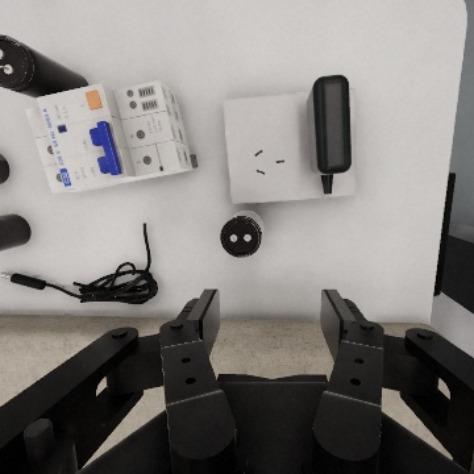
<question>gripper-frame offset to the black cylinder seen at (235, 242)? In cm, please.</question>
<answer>left by 2.5 centimetres, up by 2.0 centimetres, forward by 6.9 centimetres</answer>
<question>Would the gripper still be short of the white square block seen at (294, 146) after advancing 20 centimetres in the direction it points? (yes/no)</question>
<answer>no</answer>
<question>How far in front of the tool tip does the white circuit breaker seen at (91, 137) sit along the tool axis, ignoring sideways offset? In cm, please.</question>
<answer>5.9 centimetres</answer>
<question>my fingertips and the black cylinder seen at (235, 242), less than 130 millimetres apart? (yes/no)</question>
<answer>yes</answer>
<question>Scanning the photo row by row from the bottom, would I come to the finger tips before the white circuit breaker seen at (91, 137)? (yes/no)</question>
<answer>yes</answer>
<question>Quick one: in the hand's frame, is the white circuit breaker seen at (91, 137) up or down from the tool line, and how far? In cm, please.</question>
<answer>up by 9.1 centimetres</answer>
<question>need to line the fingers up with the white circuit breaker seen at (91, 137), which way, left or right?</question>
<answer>left</answer>
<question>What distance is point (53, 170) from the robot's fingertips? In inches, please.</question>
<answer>7.5 inches</answer>
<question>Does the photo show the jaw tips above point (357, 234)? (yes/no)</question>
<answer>no</answer>
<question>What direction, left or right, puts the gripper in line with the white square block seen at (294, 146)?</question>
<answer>right</answer>
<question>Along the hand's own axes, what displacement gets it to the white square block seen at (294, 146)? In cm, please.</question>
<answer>right by 1.9 centimetres, up by 8.9 centimetres, forward by 9.2 centimetres</answer>
